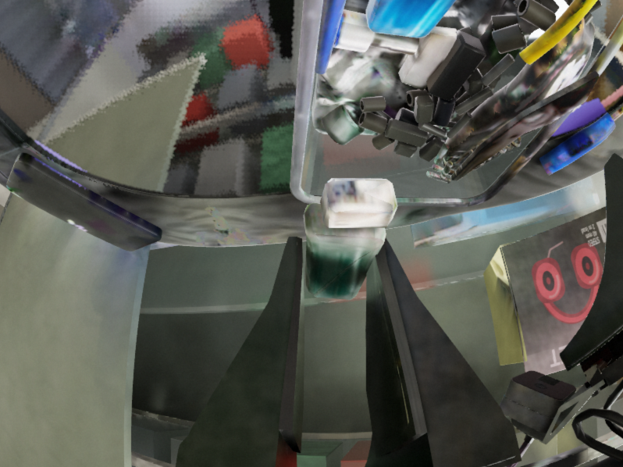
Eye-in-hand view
TCP lateral offset to the blue handled screwdriver located at column 572, row 147 (centimetres): 18.3 right
forward gap from the jaw tips along the approach axis to the black phone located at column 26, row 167 (centimetres): 7.7
the black phone left/right of gripper: left
